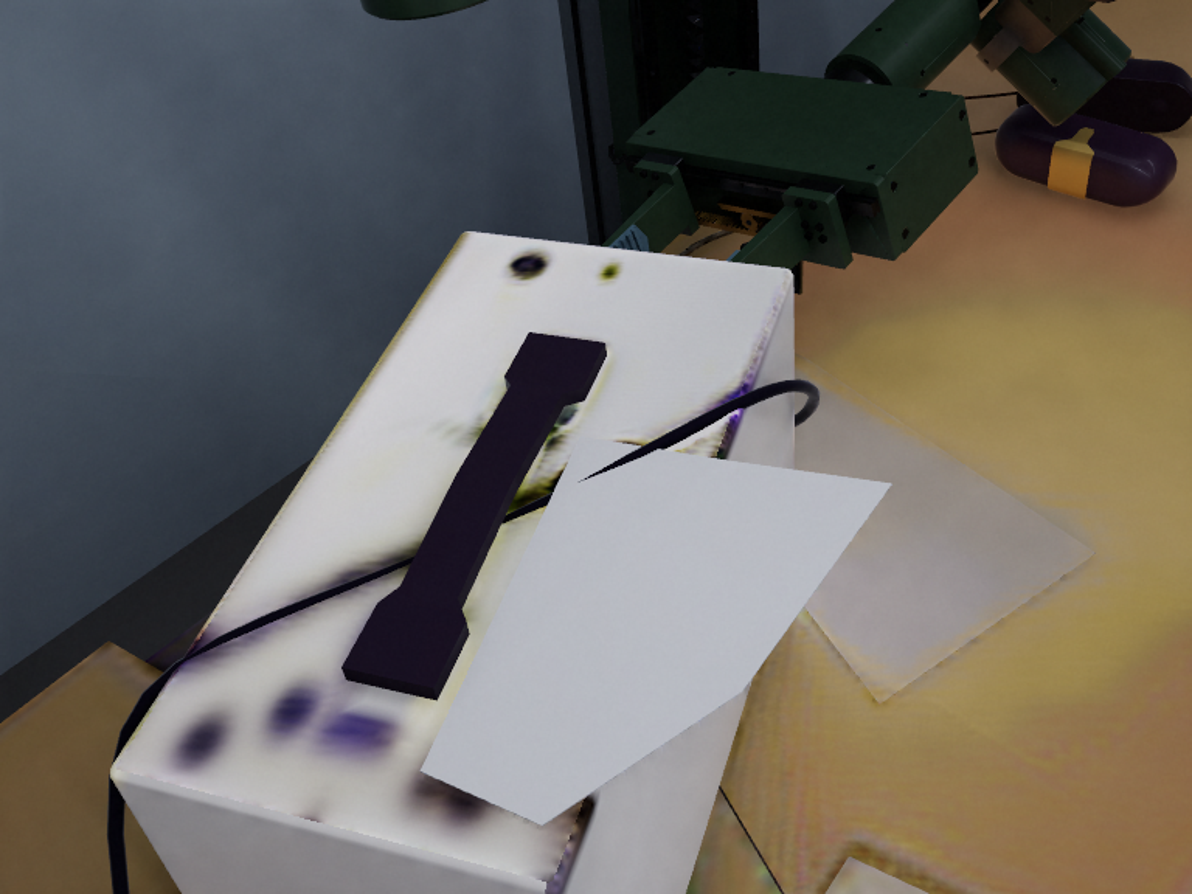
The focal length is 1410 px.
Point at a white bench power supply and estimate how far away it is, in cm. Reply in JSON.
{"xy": [304, 750], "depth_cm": 39.2}
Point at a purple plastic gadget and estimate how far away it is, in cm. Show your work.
Position in the image: (1099, 148)
Endpoints: (996, 132), (1171, 182)
Span in the image = sqrt((1171 - 996)^2 + (182 - 132)^2) = 182 px
Physical span ≈ 10.1 cm
Depth = focal length * physical span / span in the image = 1410 * 10.1 / 182 = 78.2 cm
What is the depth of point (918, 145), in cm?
62.0
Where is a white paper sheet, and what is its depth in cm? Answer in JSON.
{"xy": [644, 601], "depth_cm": 41.6}
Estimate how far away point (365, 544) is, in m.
0.45
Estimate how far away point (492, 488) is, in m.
0.44
